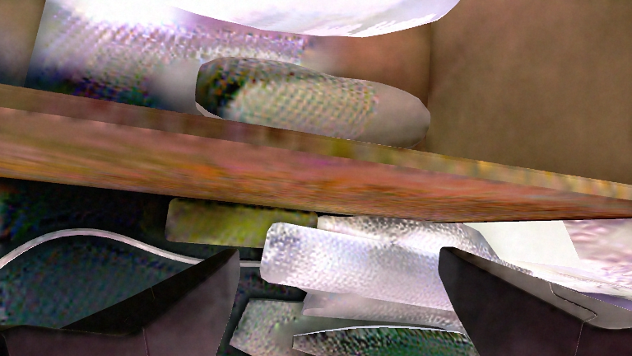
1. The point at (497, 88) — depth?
0.12 m.
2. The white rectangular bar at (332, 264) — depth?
0.13 m.
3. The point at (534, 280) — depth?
0.07 m.
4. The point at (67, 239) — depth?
0.13 m.
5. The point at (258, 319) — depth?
0.14 m.
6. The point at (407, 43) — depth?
0.17 m.
